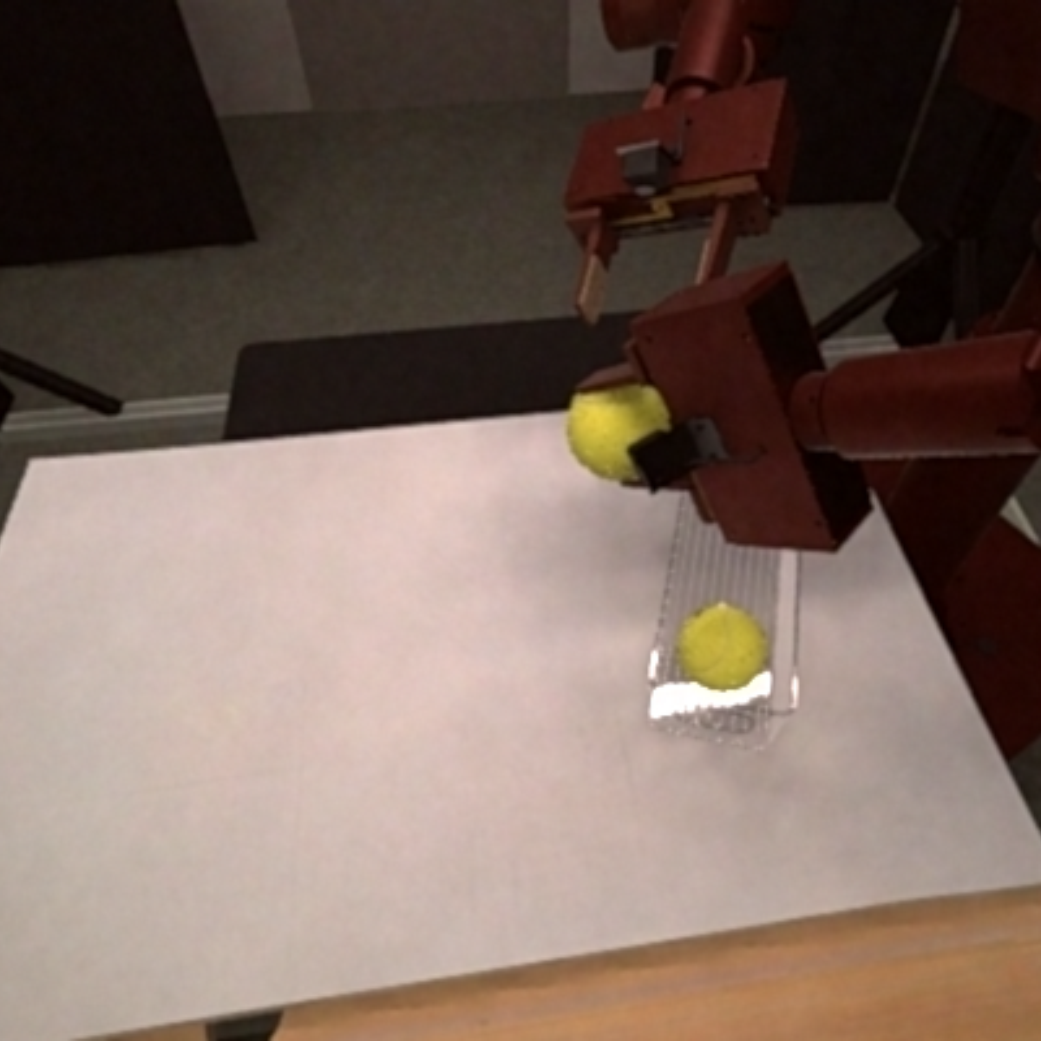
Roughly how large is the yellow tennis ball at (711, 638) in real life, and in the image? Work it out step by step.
Actual size ~ 6.5 cm
Edges: (689, 616), (754, 681)
Size in the image = sqrt((754 - 689)**2 + (681 - 616)**2) = 92 px
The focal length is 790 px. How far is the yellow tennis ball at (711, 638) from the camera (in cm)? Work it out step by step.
Distance = focal length * actual size / size in the image = 790 * 6.5 / 92 = 55.8 cm
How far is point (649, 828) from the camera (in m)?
0.55
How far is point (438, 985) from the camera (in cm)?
51.0
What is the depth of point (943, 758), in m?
0.58
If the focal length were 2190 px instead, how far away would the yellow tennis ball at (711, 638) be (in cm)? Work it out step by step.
Distance = focal length * actual size / size in the image = 2190 * 6.5 / 92 = 154.7 cm
